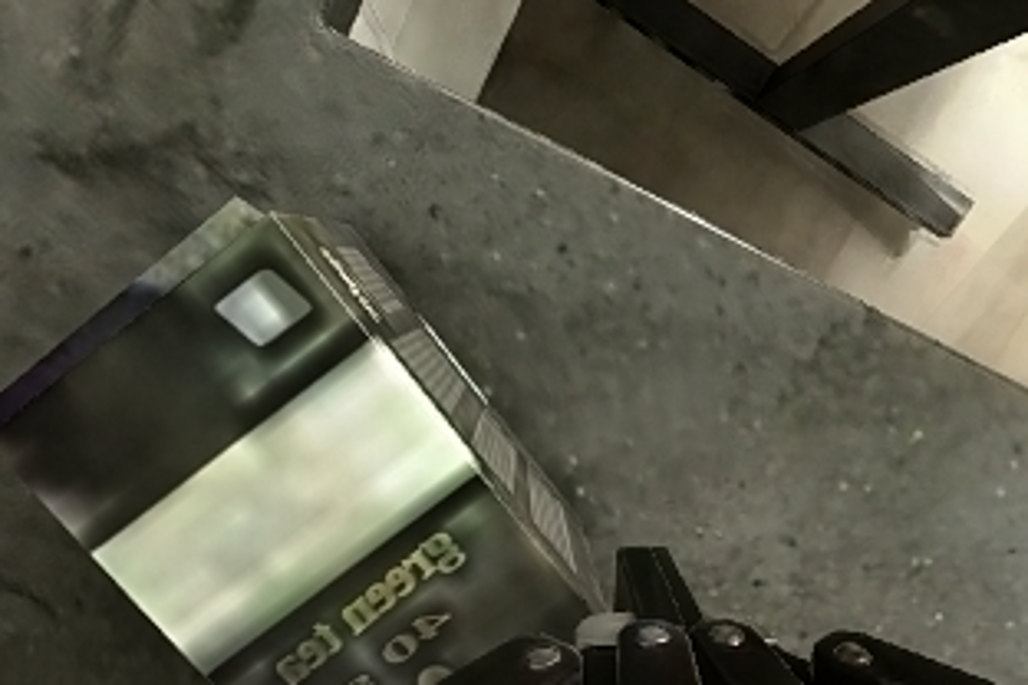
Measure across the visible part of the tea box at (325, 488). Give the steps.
Physical span ≈ 10.5 cm
Endpoints: (158, 627), (465, 372)
Span in the image = √((465 - 158)² + (627 - 372)²) = 399 px
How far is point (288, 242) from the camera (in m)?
0.17
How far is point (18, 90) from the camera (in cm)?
23.5
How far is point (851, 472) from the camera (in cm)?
26.9
